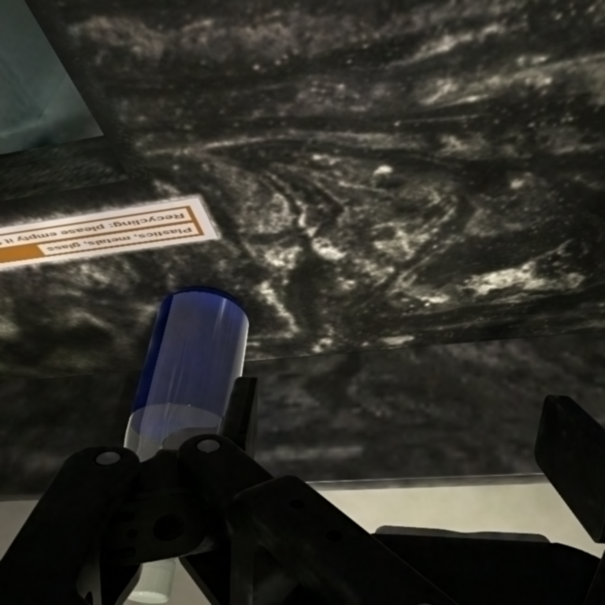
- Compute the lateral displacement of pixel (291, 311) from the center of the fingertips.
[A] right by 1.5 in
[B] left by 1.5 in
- B
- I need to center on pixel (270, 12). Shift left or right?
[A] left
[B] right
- A
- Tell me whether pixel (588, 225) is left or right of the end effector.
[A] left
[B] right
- B
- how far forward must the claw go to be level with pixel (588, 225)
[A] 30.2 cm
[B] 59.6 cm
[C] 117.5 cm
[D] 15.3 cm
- D
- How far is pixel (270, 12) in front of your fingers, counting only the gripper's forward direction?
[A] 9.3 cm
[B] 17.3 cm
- A
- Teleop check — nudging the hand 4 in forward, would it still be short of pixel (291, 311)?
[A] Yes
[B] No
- A
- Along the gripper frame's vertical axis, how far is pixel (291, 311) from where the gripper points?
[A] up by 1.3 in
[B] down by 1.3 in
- B
